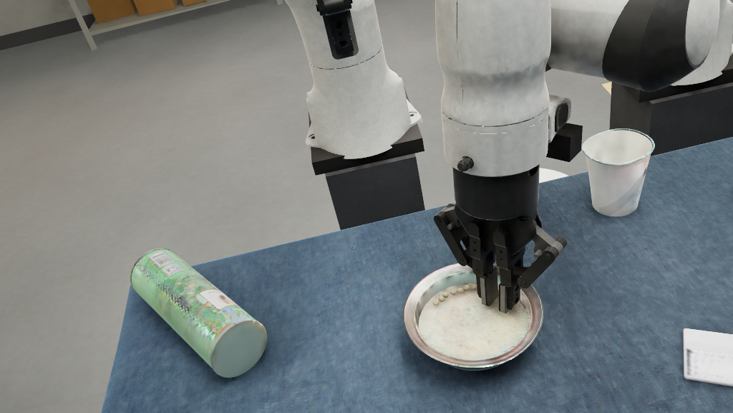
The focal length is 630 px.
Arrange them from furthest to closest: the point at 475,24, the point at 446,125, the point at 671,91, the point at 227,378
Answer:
1. the point at 671,91
2. the point at 227,378
3. the point at 446,125
4. the point at 475,24

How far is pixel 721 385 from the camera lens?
1.817 feet

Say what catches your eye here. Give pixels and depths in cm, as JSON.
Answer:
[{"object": "bowl", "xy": [532, 300], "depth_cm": 62.2}, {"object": "green chips can", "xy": [189, 318], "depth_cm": 66.7}, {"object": "white cup", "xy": [620, 194], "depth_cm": 72.7}]

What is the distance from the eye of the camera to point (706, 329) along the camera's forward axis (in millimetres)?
602

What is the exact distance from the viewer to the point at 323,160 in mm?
940

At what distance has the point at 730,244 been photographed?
68.1 centimetres

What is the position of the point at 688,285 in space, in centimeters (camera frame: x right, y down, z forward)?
(33.4, 8.2, 64.8)

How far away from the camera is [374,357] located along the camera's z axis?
653mm

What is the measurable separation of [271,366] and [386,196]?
15.18 inches

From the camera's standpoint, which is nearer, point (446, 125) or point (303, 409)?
point (446, 125)

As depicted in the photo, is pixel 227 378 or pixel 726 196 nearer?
pixel 227 378

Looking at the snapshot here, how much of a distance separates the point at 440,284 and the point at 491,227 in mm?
119

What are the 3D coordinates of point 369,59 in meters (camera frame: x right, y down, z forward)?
(0.003, -0.205, 0.871)

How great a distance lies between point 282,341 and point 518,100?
1.250ft

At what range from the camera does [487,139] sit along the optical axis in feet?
1.612

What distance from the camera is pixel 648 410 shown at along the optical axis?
1.800ft

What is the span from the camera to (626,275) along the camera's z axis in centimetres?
67.5
